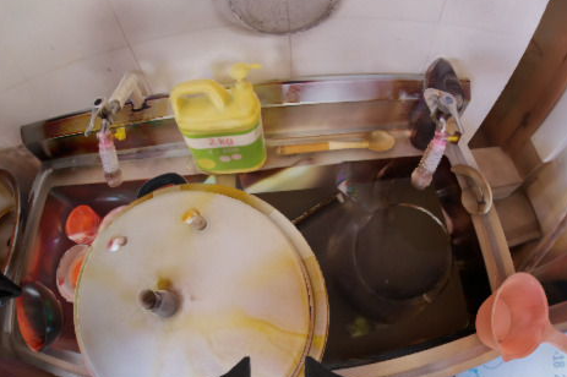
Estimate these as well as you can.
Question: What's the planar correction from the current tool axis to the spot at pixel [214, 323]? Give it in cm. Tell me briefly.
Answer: Move 5.6 centimetres to the left and 3.2 centimetres down.

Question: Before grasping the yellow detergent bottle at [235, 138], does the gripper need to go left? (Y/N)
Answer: Y.

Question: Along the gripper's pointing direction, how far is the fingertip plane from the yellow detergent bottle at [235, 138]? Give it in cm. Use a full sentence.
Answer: Projected onto the approach axis, the distance from the fingertips to the yellow detergent bottle at [235, 138] comes to 35.9 centimetres.

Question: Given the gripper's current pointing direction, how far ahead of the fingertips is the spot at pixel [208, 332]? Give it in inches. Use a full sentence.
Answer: For the fingertips to be even with the spot at pixel [208, 332], the arm must advance 3.9 inches.

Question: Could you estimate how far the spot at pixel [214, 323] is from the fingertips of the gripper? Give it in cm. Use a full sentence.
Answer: Measured at the fingertips, my distance to the spot at pixel [214, 323] is 12.2 centimetres.

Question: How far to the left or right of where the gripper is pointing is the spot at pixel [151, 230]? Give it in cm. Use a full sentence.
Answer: I need to move sideways to line up with the spot at pixel [151, 230], and the move is 13.9 centimetres to the left.

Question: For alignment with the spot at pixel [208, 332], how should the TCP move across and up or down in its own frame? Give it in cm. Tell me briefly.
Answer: Go 6.2 centimetres to the left and 4.0 centimetres down.

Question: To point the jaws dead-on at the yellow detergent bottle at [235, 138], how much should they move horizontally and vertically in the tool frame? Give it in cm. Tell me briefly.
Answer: Move 6.6 centimetres to the left and 17.5 centimetres up.

